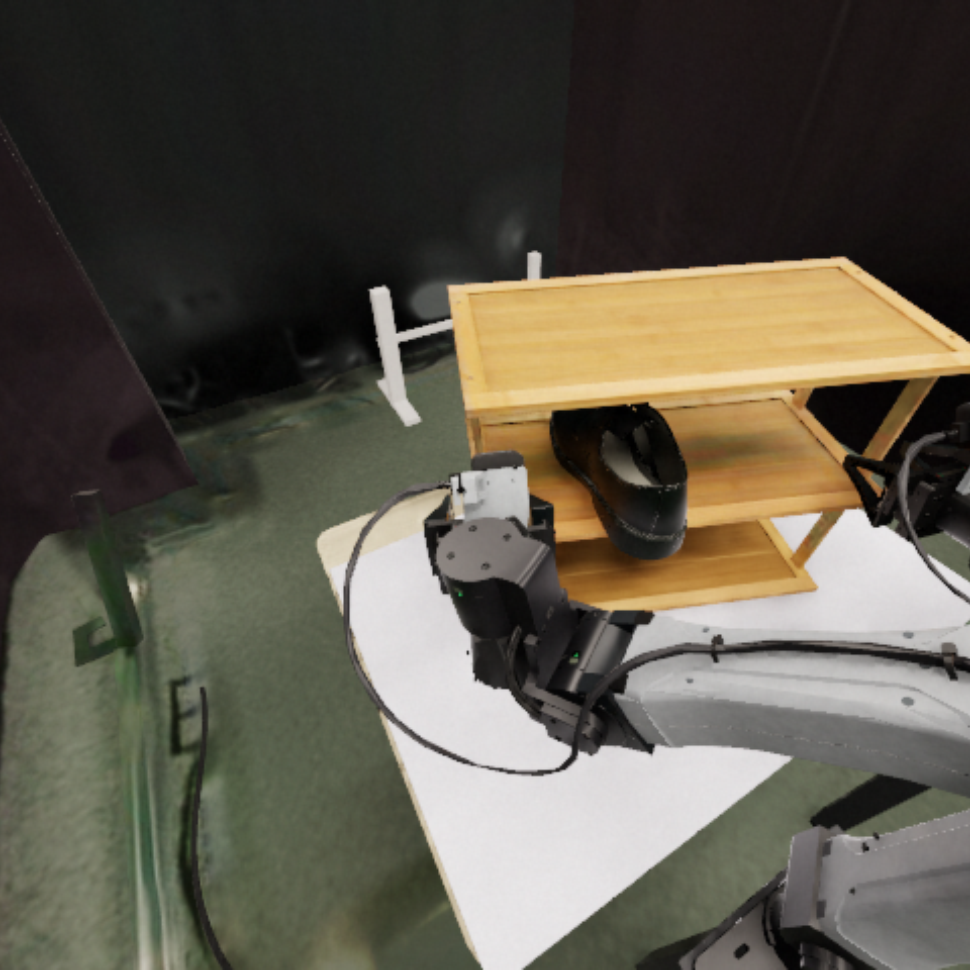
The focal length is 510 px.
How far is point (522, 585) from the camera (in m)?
0.294
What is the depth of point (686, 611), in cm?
70.0
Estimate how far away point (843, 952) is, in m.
0.338
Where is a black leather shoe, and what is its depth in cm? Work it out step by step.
Pixel: (645, 463)
Edge pixels: (592, 496), (675, 440)
Apparent size = sqrt((675 - 592)^2 + (496 - 440)^2) = 100 px
Real size: about 10.5 cm
Distance = focal length * real size / apparent size = 510 * 10.5 / 100 = 53.5 cm
